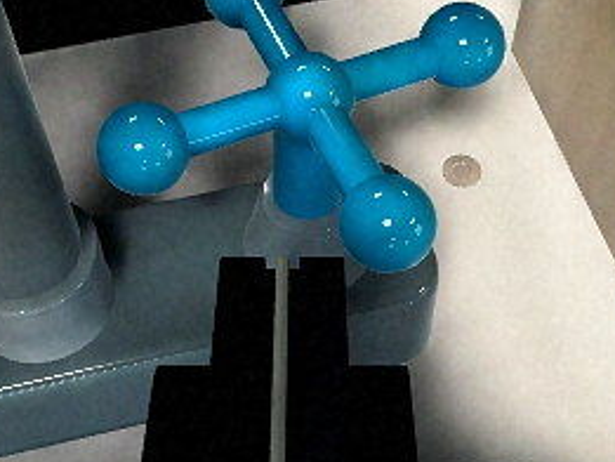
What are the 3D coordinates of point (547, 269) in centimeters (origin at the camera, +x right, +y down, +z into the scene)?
(4.5, 0.7, 20.7)

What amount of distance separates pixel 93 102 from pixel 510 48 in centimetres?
9.0

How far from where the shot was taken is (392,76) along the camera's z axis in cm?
15.6

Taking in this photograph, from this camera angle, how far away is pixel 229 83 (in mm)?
232

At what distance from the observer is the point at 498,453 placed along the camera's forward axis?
7.40 inches

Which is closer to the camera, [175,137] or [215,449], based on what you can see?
[215,449]

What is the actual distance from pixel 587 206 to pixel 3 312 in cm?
11.4

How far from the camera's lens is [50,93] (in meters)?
0.231

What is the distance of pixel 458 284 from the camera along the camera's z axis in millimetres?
206

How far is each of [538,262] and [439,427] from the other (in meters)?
0.039

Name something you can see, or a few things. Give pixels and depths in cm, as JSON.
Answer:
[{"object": "blue faucet handle", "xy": [373, 206], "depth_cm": 13.7}]

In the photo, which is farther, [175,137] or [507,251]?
[507,251]

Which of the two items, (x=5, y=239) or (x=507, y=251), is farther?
(x=507, y=251)

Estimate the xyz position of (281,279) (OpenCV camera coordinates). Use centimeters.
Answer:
(-0.3, 0.5, 12.3)

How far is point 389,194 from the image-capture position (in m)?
0.137

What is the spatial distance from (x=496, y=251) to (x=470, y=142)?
26mm

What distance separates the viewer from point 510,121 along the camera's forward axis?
0.227 meters

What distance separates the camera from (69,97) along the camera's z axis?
0.230 meters
